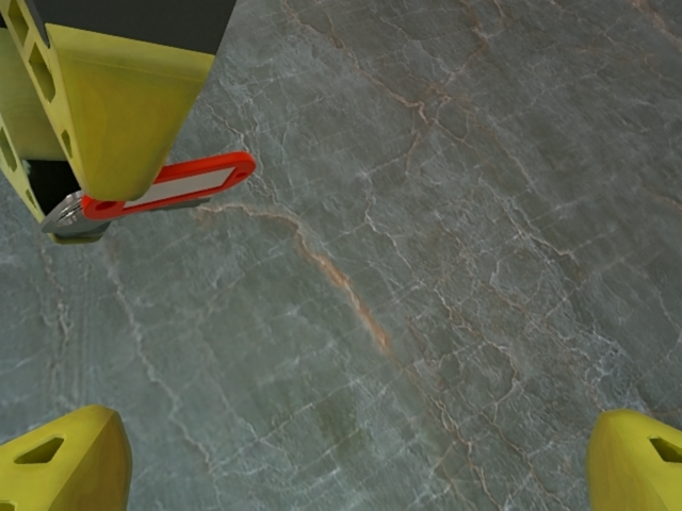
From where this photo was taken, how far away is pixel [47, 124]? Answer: Roughly 0.201 m from the viewpoint.
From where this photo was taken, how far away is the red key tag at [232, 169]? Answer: Roughly 0.195 m from the viewpoint.
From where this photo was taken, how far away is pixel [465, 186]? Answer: Roughly 0.334 m from the viewpoint.
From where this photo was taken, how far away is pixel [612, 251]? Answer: Roughly 0.320 m from the viewpoint.
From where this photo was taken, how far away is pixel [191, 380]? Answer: Roughly 0.278 m from the viewpoint.
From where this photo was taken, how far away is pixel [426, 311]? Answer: Roughly 0.299 m from the viewpoint.
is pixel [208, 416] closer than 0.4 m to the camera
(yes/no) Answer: Yes
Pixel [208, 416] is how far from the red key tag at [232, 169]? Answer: Around 0.115 m.
